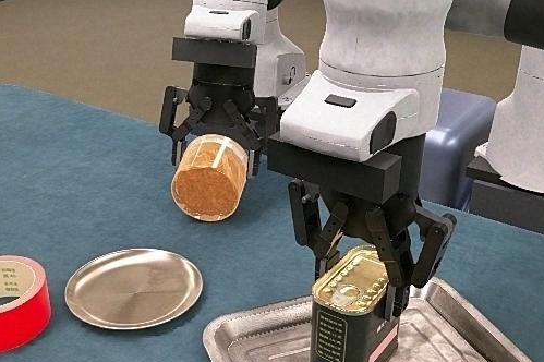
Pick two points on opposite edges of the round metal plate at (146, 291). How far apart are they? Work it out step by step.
Actual span ~ 14.2 cm
Opposite edges: (65, 289), (202, 289)
Span in the image = 202 - 65 = 137 px
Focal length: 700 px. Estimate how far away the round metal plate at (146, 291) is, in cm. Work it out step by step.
Distance from the camera = focal length * actual span / span in the image = 700 * 14.2 / 137 = 72.6 cm
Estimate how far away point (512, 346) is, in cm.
62.1
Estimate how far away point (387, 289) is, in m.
0.566
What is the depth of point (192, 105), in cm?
85.7
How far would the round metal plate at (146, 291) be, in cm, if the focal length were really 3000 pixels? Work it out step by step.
Distance from the camera = focal length * actual span / span in the image = 3000 * 14.2 / 137 = 310.9 cm
